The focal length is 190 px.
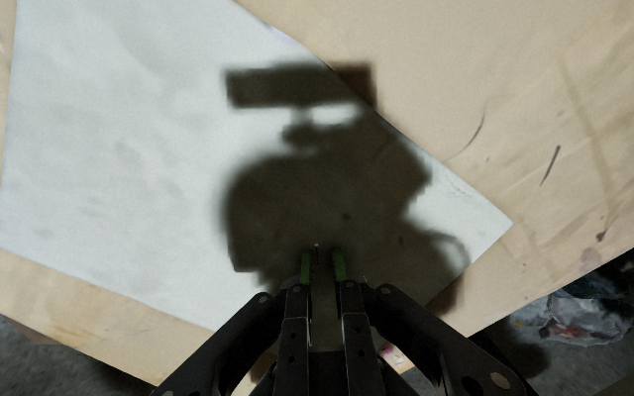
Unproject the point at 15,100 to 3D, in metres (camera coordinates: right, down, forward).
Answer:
(-0.183, -0.059, 0.115)

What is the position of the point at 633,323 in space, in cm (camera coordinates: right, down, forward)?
(121.4, 48.1, 72.6)

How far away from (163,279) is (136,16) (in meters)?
0.181

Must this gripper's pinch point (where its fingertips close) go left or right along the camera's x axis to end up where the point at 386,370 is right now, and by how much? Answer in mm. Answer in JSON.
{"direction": "right", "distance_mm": 22}

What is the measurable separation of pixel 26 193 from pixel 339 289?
228mm

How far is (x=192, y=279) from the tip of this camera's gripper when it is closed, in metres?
0.113

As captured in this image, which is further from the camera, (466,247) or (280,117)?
(466,247)

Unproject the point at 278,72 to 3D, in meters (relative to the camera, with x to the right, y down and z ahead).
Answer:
(-0.023, -0.074, 0.112)

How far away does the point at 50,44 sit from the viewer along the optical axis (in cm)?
10.6

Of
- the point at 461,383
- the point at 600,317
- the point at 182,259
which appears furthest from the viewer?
the point at 600,317

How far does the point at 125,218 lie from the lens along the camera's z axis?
5.59 inches

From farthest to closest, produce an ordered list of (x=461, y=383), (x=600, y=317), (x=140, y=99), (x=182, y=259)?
(x=600, y=317) > (x=182, y=259) > (x=140, y=99) > (x=461, y=383)

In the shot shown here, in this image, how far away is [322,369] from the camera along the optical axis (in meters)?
0.074

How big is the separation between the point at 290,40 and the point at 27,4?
0.455ft

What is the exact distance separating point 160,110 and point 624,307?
1.477 meters

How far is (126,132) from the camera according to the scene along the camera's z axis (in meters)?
0.122

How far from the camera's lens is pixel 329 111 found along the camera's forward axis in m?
0.120

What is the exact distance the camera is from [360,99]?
11.8 cm

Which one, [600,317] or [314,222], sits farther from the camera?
[600,317]

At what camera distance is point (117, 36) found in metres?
0.105

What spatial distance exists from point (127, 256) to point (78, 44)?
144 millimetres

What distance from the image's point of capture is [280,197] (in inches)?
5.47

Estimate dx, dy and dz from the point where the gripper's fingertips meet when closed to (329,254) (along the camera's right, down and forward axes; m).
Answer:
(0.006, -0.004, 0.001)

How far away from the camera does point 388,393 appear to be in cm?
6.6

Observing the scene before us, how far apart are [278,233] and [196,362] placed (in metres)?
0.084

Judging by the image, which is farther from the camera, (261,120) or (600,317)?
(600,317)

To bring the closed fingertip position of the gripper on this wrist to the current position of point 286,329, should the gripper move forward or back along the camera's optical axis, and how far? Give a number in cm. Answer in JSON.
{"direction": "back", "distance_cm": 7.2}
